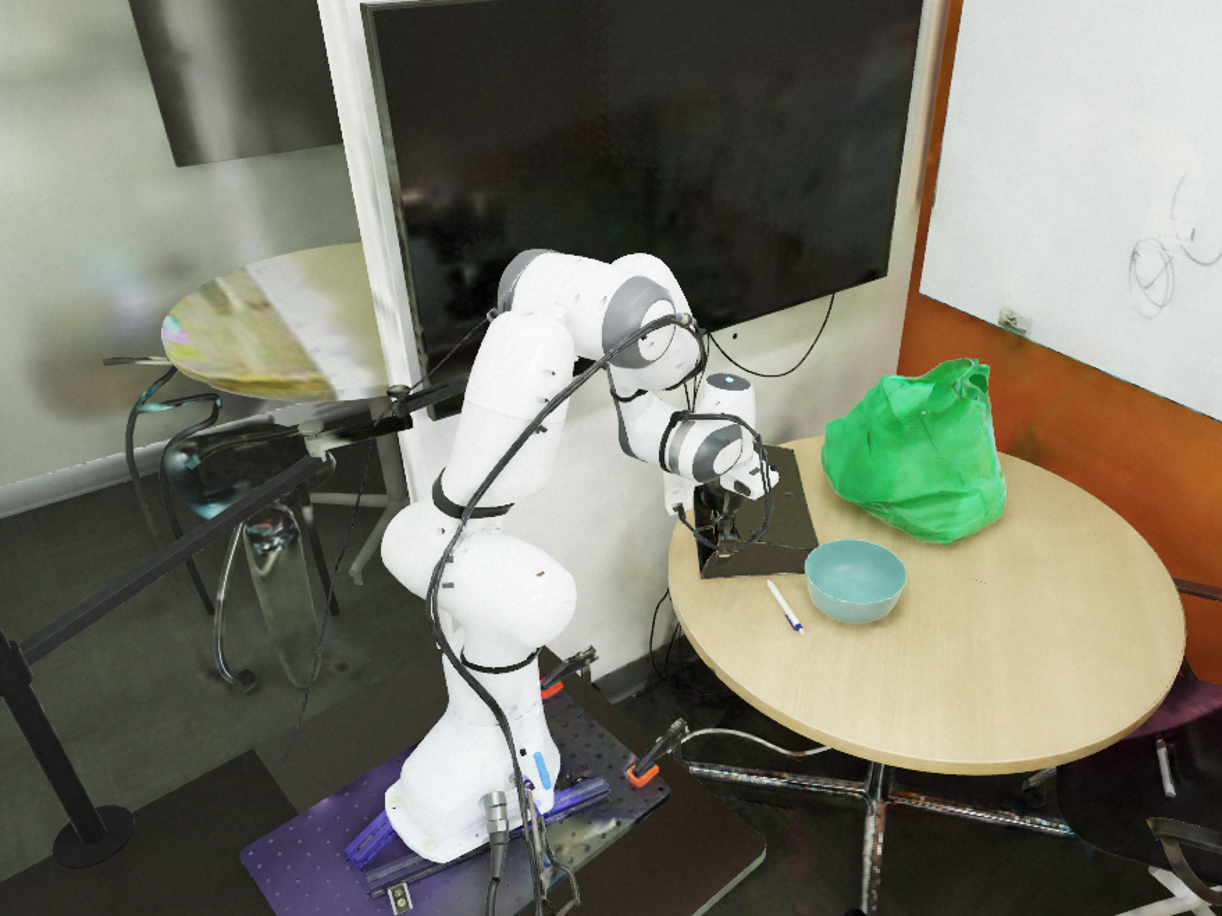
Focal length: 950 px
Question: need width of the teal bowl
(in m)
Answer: 0.17 metres.

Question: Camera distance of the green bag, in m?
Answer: 1.72 metres.

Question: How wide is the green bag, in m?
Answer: 0.32 metres.

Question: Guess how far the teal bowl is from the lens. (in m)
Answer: 1.68 metres.

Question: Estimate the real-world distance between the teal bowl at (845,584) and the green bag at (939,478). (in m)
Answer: 0.26 metres.

